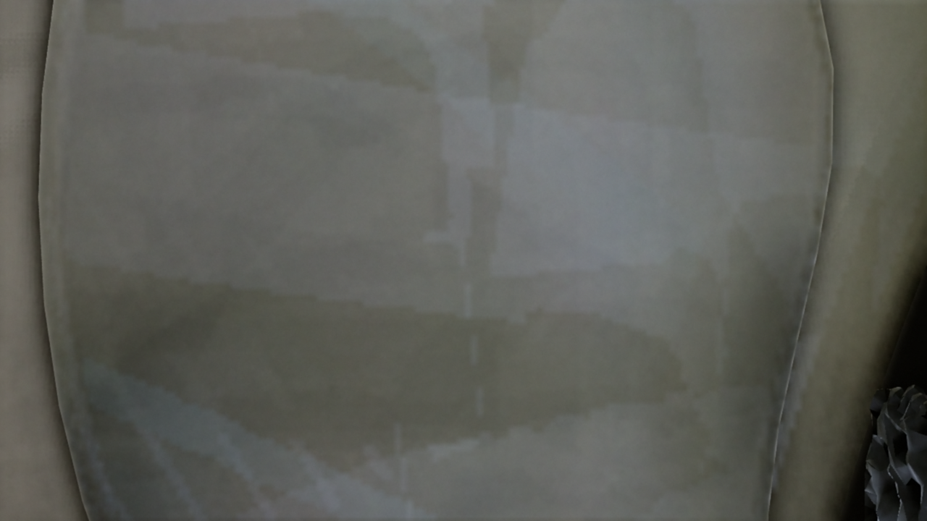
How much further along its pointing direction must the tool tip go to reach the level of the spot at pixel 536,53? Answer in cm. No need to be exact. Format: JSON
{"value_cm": 2}
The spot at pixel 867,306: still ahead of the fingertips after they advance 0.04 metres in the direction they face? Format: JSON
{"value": false}
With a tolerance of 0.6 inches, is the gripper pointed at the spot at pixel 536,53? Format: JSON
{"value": false}
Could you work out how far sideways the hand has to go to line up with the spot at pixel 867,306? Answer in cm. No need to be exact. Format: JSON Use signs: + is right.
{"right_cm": 6}
